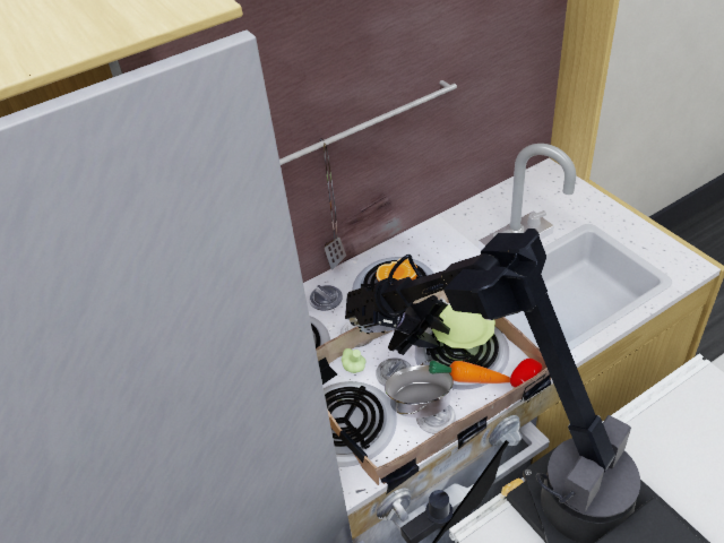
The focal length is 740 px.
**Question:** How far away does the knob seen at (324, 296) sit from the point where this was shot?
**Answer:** It's 1.189 m away.

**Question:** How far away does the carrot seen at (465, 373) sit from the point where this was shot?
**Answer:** It's 1.019 m away.

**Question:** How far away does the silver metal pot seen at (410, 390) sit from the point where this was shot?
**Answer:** It's 1.051 m away.

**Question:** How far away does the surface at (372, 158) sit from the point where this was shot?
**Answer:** It's 1.159 m away.

